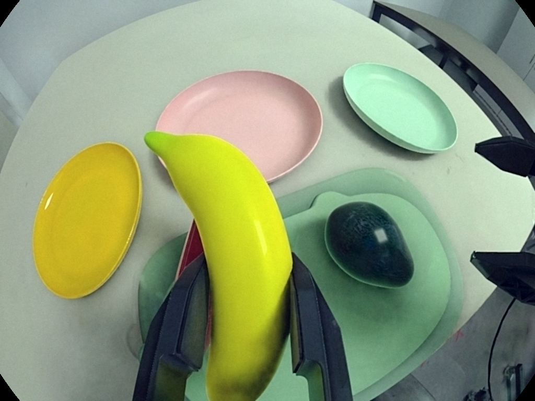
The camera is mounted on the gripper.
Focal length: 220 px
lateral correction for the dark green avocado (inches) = right 2.6
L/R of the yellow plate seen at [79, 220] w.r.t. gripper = left
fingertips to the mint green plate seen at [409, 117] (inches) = 12.2
